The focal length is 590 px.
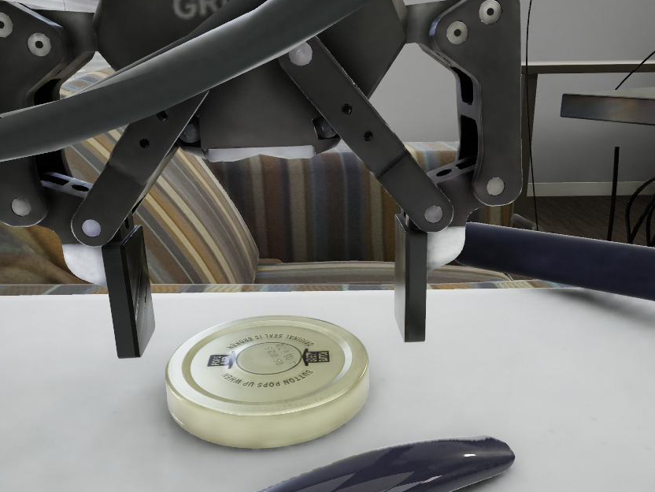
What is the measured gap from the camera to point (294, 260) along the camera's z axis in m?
1.06

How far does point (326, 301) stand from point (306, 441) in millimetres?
99

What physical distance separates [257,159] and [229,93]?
0.87 m

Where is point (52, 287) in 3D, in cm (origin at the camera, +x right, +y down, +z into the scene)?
(-19.5, 2.9, 41.8)

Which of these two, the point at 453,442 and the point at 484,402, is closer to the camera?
the point at 453,442

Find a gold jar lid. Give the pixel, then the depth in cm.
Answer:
(278,371), 18.4 cm

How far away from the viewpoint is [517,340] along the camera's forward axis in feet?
0.73

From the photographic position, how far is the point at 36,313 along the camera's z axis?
0.837 feet

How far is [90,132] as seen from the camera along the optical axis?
0.07 meters

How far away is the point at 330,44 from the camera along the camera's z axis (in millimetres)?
155

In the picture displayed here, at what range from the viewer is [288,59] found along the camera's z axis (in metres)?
0.15

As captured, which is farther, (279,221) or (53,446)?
(279,221)

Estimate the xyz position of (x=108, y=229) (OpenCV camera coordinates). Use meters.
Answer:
(-0.062, -0.005, 0.166)

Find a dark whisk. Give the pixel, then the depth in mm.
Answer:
[627,272], 238 mm

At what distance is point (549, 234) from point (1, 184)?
8.83 inches

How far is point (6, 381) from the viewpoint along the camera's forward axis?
0.664 ft

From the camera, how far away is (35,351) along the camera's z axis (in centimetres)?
22.3

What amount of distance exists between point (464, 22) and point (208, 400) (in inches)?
4.92

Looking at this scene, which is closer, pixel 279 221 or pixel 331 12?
pixel 331 12
